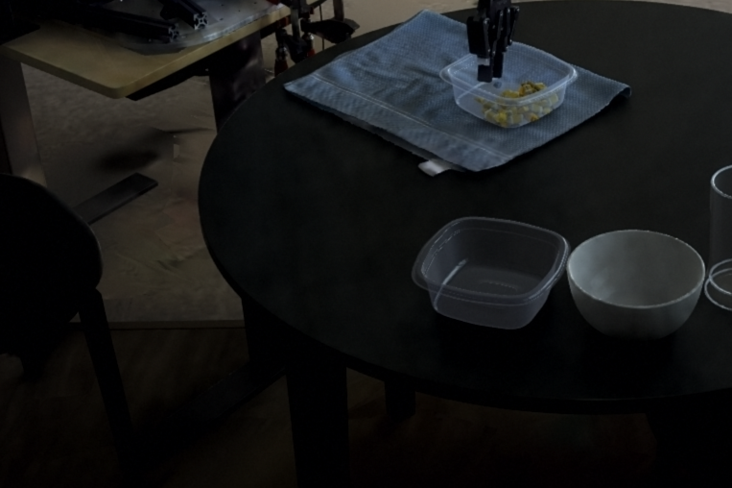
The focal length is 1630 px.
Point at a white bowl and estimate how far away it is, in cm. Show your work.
Location: (604, 273)
Edges: (570, 286), (702, 286)
Apparent size = 702 − 570 = 132 px
True size ≈ 14.9 cm
Distance = focal length × true size / apparent size = 1630 × 14.9 / 132 = 184.0 cm
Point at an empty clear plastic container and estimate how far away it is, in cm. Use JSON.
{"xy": [502, 284], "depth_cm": 201.6}
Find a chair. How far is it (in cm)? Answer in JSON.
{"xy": [42, 259], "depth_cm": 264.5}
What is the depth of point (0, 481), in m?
2.903
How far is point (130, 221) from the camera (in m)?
3.633
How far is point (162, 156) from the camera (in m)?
3.878
